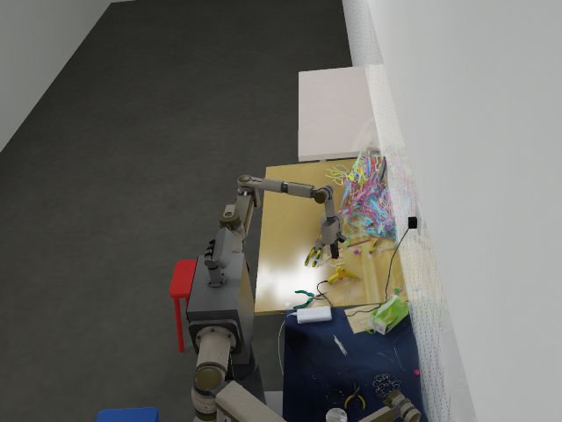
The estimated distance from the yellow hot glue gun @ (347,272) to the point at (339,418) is 2.4ft.
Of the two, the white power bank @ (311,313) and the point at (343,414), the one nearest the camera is the point at (343,414).
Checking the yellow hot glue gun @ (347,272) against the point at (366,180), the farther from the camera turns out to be the point at (366,180).
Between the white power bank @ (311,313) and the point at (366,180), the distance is 3.3ft.
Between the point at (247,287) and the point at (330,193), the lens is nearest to the point at (247,287).
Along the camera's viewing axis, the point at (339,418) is 7.4ft out.
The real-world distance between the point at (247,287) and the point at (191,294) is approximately 0.8ft.
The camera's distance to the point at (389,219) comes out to 10.1ft.
